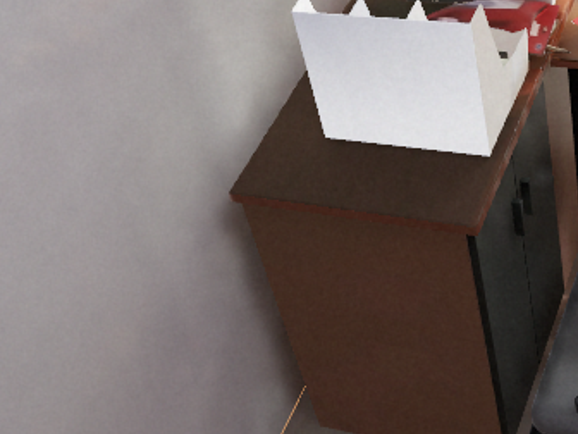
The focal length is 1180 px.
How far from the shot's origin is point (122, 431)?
2151mm

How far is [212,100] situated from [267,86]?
0.732ft

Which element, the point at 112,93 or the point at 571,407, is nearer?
the point at 112,93

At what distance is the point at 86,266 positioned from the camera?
6.518 ft

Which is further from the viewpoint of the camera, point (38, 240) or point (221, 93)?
point (221, 93)

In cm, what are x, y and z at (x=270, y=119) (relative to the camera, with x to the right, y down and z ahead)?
(-3.8, -20.5, 250.5)

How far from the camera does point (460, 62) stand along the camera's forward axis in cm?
201.0

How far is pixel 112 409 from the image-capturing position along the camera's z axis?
2.111 m

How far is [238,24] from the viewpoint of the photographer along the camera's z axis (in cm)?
232.9

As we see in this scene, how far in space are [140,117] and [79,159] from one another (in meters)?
0.176

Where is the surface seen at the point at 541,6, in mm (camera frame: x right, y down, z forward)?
(514, -431, 2380)

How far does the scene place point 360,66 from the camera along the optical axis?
6.931 ft

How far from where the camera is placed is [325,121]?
2.251 meters

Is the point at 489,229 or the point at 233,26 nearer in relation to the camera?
the point at 489,229

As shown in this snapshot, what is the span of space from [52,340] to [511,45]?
101.9cm

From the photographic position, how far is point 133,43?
2.021 metres

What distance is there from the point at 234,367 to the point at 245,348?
5.2cm
